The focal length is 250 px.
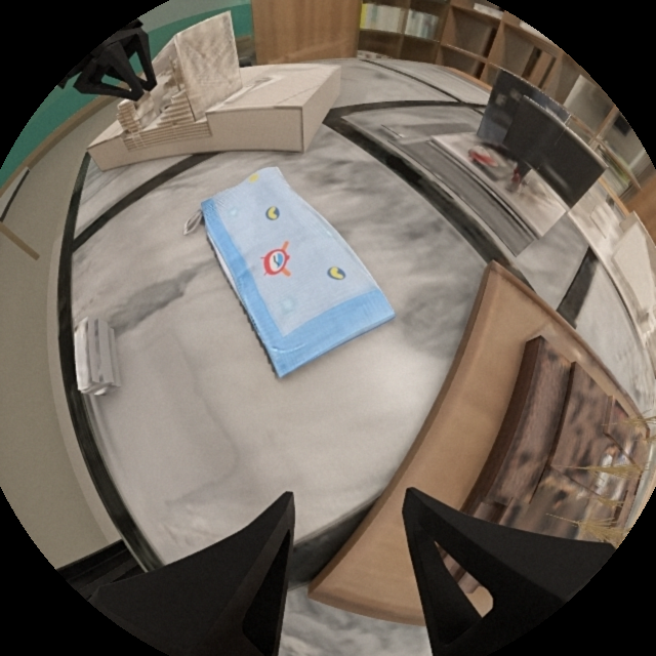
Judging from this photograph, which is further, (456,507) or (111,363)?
(111,363)

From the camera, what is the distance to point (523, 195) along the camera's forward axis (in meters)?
0.335

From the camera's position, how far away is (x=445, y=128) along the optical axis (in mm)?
414

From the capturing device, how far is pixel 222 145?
0.333 metres

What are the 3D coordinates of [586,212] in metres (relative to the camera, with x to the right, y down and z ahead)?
(0.715, -0.319, 0.370)

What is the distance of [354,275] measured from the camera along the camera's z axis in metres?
0.240

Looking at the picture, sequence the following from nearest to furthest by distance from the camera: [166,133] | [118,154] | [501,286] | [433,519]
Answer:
[433,519] < [501,286] < [166,133] < [118,154]

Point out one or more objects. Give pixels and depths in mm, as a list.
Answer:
- white architectural model (185,115): 264 mm
- light blue towel (327,283): 236 mm
- white block (112,340): 228 mm
- dark grey panels (519,136): 222 mm

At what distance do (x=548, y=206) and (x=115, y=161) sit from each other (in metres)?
0.966

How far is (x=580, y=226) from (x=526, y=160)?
308mm

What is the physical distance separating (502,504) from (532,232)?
41.9 cm

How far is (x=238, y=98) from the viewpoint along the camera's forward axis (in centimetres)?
27.5

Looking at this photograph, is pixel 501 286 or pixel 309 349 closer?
pixel 309 349

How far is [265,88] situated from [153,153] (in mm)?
261

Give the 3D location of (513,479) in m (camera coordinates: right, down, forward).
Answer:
(0.180, 0.147, 0.166)

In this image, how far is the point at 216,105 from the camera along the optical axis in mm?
272

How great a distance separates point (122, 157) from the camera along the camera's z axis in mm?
331

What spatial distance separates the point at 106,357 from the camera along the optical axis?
0.660 ft
